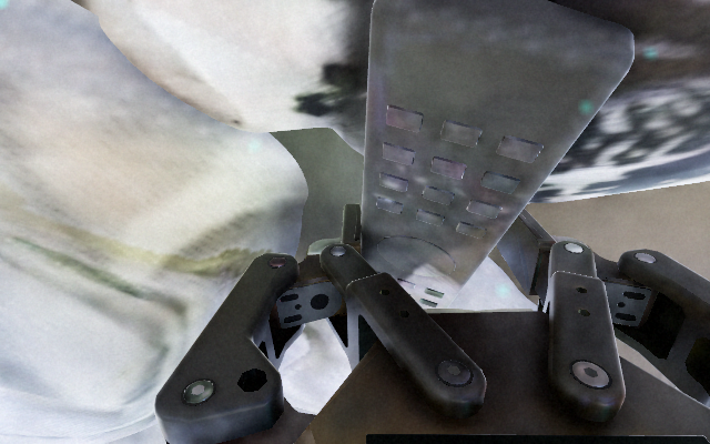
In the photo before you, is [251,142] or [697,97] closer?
[697,97]

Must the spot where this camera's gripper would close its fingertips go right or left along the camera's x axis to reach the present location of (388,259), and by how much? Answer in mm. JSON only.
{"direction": "left", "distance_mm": 19}

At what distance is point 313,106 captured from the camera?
99mm

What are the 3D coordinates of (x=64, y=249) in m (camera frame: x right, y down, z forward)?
(-0.082, 0.008, 0.109)

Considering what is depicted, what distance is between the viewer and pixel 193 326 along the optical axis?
0.153 metres

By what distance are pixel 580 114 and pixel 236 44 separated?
69mm

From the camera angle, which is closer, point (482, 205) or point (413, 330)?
point (413, 330)

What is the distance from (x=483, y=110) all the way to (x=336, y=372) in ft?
0.678

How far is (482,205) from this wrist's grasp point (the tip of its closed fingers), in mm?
68

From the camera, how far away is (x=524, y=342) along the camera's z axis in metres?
0.087

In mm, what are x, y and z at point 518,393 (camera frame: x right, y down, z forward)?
(32, 34, 75)

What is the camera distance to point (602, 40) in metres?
0.062

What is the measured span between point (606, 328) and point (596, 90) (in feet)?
0.162

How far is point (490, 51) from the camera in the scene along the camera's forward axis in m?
0.067

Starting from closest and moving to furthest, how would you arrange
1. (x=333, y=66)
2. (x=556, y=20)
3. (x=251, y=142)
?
(x=556, y=20) → (x=333, y=66) → (x=251, y=142)

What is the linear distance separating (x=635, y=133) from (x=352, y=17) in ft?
0.220

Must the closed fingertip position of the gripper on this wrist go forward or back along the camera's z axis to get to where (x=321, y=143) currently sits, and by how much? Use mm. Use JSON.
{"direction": "forward", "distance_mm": 50}

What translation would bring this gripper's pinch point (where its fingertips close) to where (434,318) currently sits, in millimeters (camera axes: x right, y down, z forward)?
(-12, 26, -75)

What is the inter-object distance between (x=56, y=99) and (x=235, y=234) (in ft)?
0.224

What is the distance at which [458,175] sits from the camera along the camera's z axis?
0.096 metres

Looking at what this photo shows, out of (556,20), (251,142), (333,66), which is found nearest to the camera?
(556,20)

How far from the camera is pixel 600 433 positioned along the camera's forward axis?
2.66 inches

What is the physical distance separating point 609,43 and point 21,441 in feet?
0.847

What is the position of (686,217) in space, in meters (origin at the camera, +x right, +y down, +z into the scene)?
(0.155, -0.002, 0.179)

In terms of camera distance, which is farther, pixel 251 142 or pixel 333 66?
pixel 251 142

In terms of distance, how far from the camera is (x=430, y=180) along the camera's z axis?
0.335 feet

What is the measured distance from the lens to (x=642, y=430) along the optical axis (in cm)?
6.8
